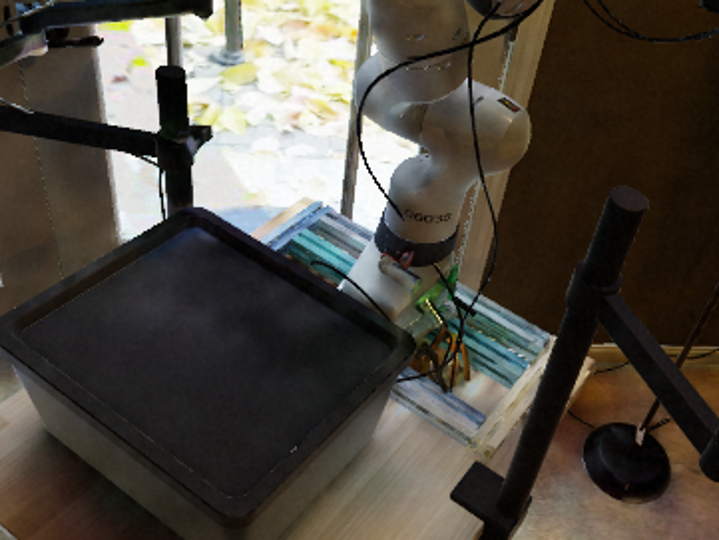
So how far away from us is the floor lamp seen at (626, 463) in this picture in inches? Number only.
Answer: 78.5
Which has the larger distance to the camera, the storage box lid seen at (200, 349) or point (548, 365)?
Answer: storage box lid seen at (200, 349)
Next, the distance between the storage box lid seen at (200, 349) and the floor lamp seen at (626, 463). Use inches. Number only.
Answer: 52.2
